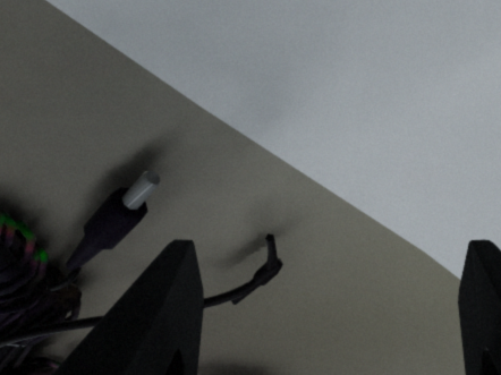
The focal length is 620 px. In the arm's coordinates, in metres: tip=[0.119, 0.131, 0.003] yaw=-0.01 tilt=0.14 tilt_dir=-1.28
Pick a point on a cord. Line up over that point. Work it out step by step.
Cord: pixel (7, 260)
Spot straight below the gripper: (318, 24)
Offset right in the image ≈ -0.090 m
Offset up in the image ≈ -0.071 m
Image right, in the arm's axes = (cos(yaw), sin(yaw)) = (cos(-0.01), sin(-0.01)) = (1.000, -0.010)
Image up, in the arm's axes = (-sin(yaw), cos(yaw)) = (0.010, 1.000)
Move = offset right · image right + offset up · image up = -0.090 · (1.000, -0.010) + (-0.071) · (0.010, 1.000) = (-0.091, -0.070) m
Goal = tip + move = (0.119, 0.131) + (-0.091, -0.070) = (0.028, 0.061) m
Distance to move = √((-0.091)² + (-0.070)²) = 0.115 m
Lined up before the move (within 0.02 m)? 0.115 ≥ 0.02, so no
